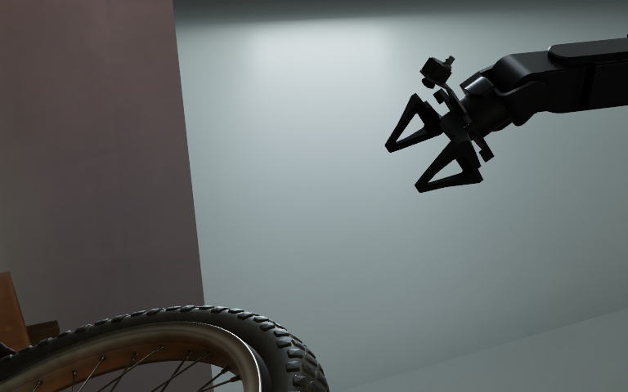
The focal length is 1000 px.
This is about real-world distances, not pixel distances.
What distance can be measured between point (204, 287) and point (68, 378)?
70.92 inches

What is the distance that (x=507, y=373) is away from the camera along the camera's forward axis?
7.476ft

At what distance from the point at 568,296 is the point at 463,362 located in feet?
1.351

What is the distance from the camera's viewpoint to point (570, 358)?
232.1cm

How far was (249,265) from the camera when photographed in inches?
111.68

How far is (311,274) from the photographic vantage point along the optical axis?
2.762 m

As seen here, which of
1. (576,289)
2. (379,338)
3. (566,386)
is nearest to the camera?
(566,386)

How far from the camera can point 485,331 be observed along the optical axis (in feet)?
8.031

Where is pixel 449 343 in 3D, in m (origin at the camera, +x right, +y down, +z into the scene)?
(0.325, 0.354, 2.407)

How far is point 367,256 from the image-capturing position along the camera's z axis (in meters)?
2.845

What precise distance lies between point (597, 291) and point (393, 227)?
662mm

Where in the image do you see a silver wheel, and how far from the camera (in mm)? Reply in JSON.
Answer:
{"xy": [249, 371], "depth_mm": 750}

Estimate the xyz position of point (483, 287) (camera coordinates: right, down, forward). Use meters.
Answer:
(0.447, 0.240, 2.645)

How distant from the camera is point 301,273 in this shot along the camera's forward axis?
9.103 feet

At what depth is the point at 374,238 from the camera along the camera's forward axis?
9.668ft

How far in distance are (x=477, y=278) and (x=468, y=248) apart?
178 mm

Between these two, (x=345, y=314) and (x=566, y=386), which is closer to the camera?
(x=566, y=386)

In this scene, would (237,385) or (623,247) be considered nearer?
(237,385)
